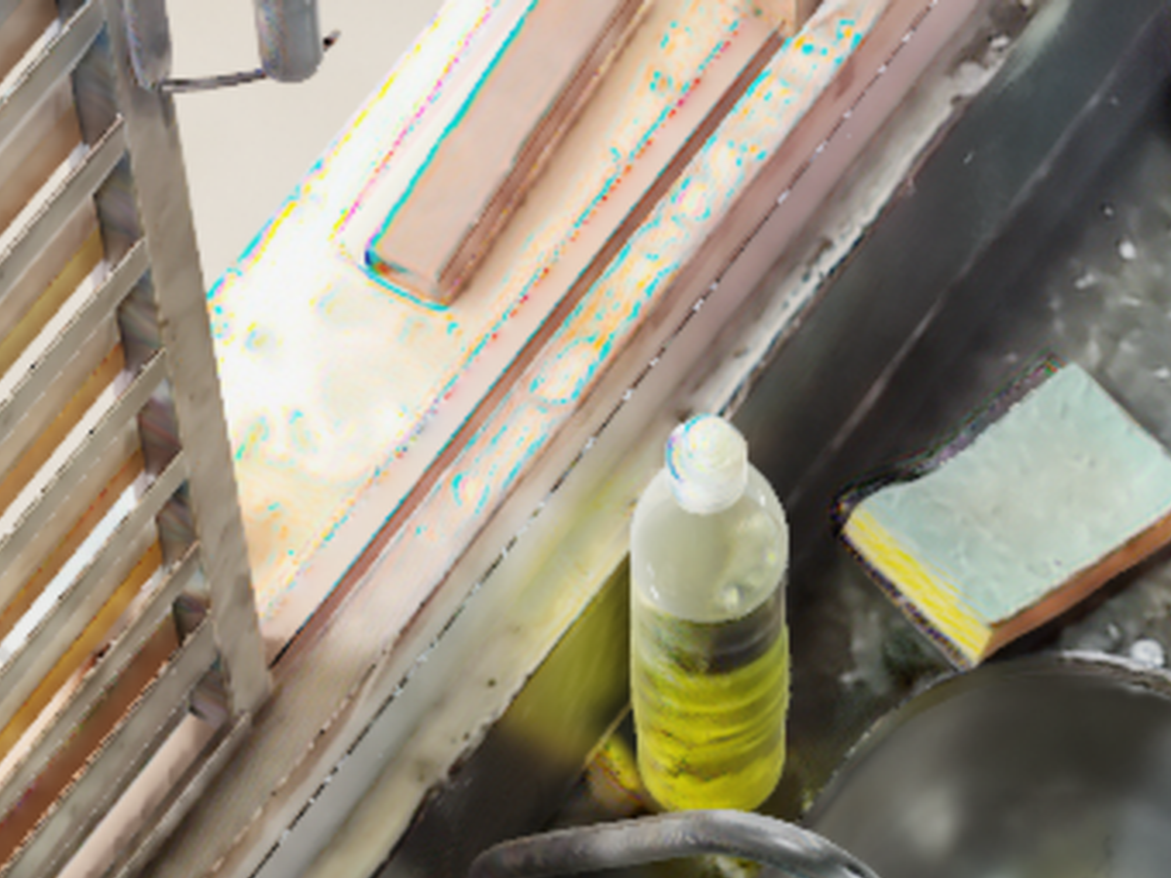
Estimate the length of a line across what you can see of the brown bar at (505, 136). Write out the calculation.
Physical size ≈ 3.1 cm
Edge pixels: (461, 106), (537, 158)
Size in pixels = √((537 - 461)² + (158 - 106)²) = 92 px
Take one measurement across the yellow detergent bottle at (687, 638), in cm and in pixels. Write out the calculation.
Physical size ≈ 5.4 cm
Edge pixels: (631, 638), (788, 638)
Size in pixels = 788 - 631 = 157 px
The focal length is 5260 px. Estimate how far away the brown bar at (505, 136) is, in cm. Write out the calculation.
Distance from the camera = focal length · physical size / size in pixels = 5260 · 3.1 / 92 = 177.2 cm
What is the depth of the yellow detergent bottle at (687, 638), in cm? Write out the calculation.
Distance from the camera = focal length · physical size / size in pixels = 5260 · 5.4 / 157 = 180.9 cm
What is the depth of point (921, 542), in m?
1.912
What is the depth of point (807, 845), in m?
1.608
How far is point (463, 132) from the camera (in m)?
1.808
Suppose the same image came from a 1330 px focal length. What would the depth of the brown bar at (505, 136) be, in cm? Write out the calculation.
Distance from the camera = focal length · physical size / size in pixels = 1330 · 3.1 / 92 = 44.8 cm
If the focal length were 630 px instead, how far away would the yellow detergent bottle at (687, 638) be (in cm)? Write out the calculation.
Distance from the camera = focal length · physical size / size in pixels = 630 · 5.4 / 157 = 21.7 cm
